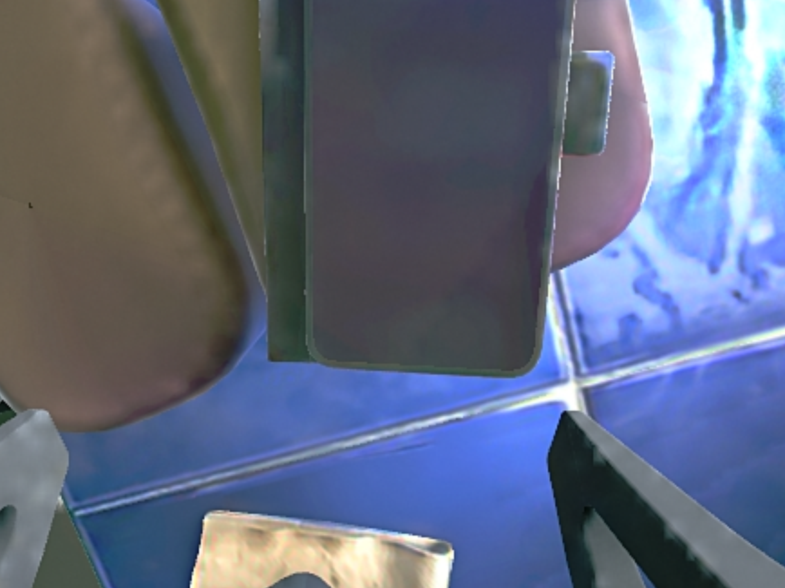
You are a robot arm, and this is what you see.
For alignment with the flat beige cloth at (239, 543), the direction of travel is left.
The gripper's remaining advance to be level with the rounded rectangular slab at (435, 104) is 87 mm.
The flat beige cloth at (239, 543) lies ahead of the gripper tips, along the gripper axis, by 98 mm.
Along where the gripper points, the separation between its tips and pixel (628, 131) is 102 mm.
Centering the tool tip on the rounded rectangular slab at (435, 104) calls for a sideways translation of 31 mm right.
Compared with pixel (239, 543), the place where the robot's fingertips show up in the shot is higher.
